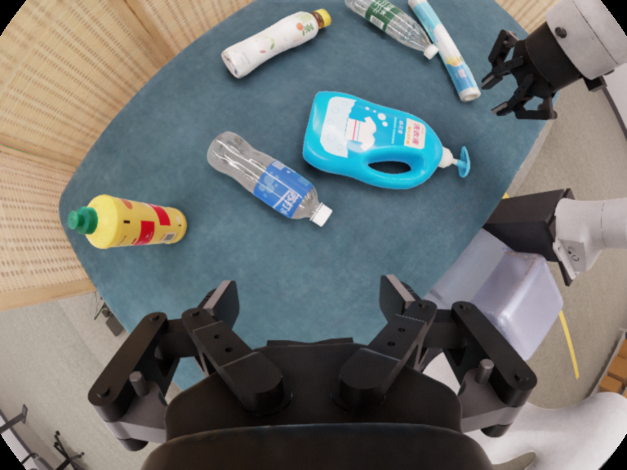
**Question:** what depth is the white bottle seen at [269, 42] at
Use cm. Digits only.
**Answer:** 35.6

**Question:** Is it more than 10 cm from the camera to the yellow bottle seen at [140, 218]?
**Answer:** Yep.

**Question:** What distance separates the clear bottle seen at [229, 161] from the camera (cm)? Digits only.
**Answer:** 34.9

